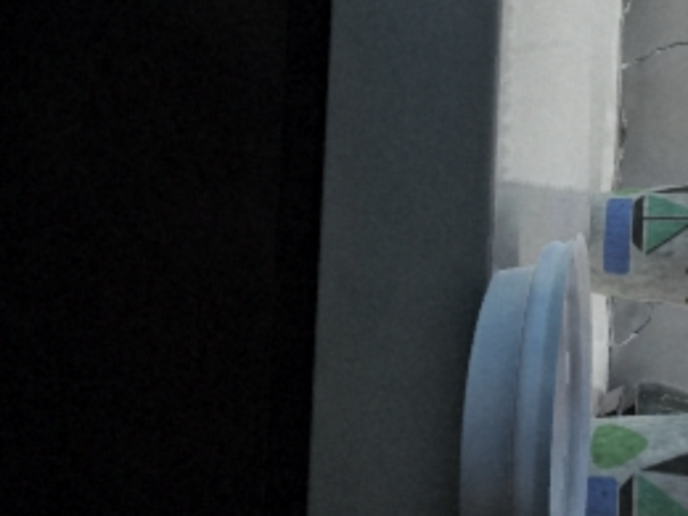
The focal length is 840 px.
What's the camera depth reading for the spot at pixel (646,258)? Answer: 432 millimeters
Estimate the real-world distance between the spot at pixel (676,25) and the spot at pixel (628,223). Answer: 360 millimeters
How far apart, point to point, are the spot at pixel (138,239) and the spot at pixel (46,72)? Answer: 47 millimeters
